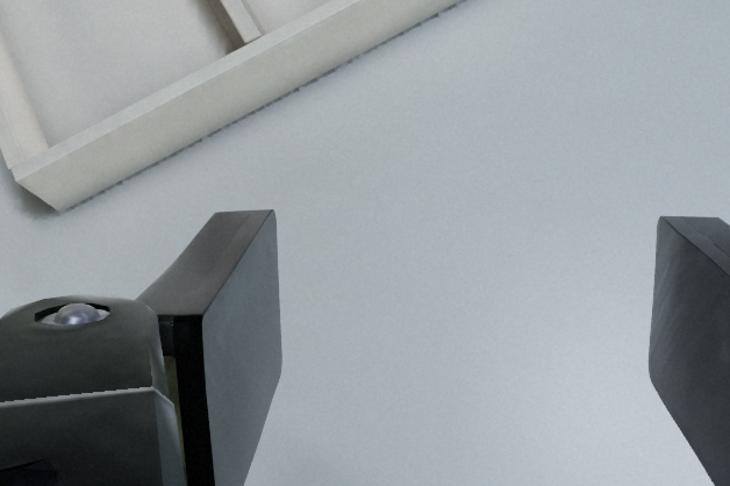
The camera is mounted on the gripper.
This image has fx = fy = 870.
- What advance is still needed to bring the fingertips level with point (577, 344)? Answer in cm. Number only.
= 13.8
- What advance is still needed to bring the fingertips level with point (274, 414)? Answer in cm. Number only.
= 13.5
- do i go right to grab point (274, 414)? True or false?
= False.
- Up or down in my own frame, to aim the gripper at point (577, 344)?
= down
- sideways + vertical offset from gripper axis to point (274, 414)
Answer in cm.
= left by 4.9, down by 8.7
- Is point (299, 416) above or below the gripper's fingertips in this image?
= Below.
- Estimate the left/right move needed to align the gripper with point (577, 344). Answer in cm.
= right by 4.2
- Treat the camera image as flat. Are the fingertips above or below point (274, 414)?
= Above.
